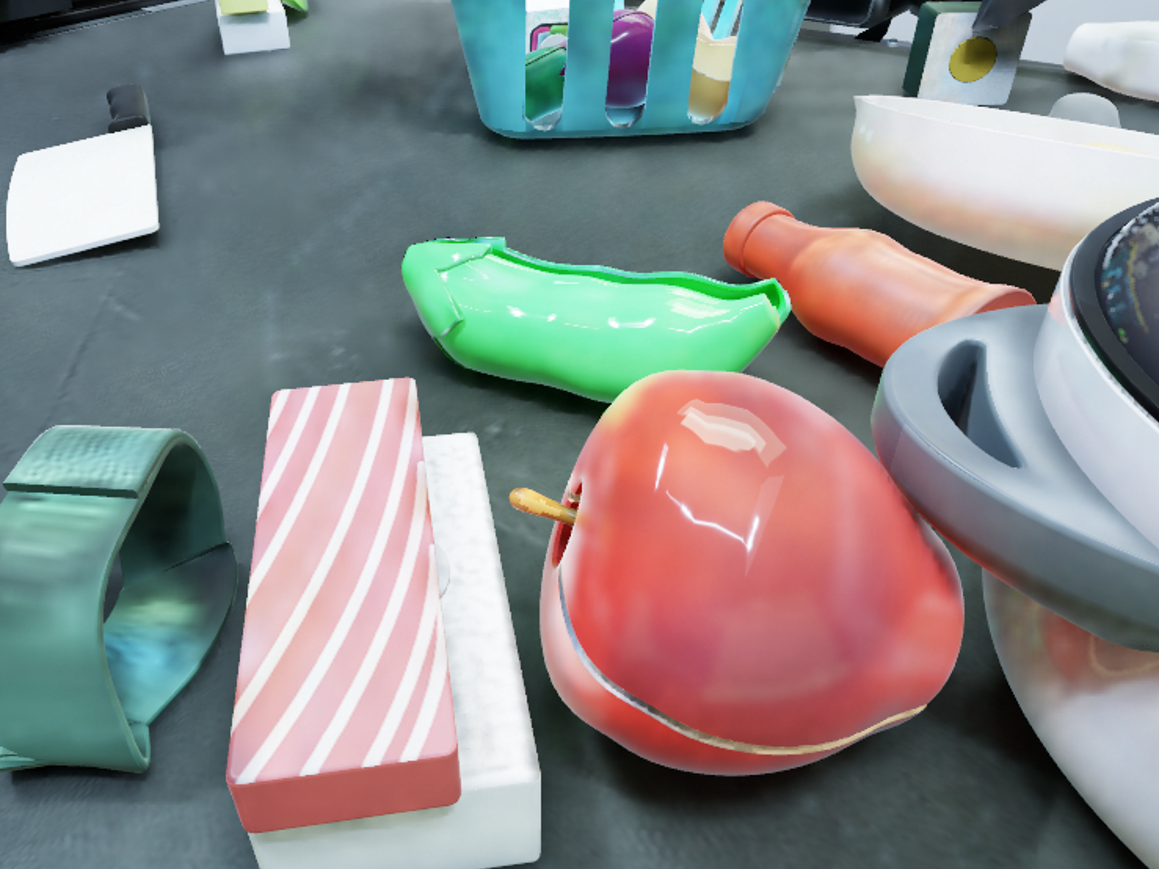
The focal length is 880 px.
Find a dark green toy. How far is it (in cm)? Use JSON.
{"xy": [160, 502], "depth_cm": 15.9}
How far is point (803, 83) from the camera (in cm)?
40.7
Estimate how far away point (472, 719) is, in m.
0.113
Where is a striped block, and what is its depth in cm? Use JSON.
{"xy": [353, 487], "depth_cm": 13.3}
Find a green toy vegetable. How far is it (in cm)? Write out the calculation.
Pixel: (523, 306)
Edges: (410, 298), (754, 360)
Apparent size = sqrt((754 - 410)^2 + (360 - 298)^2) = 350 px
Physical size: about 7.8 cm
Distance from the camera = focal length * physical size / apparent size = 880 * 7.8 / 350 = 19.6 cm
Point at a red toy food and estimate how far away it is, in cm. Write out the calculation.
Pixel: (736, 518)
Edges: (575, 463), (947, 679)
Apparent size = sqrt((947 - 575)^2 + (679 - 463)^2) = 430 px
Physical size: about 5.4 cm
Distance from the camera = focal length * physical size / apparent size = 880 * 5.4 / 430 = 11.1 cm
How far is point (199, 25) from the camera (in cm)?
55.4
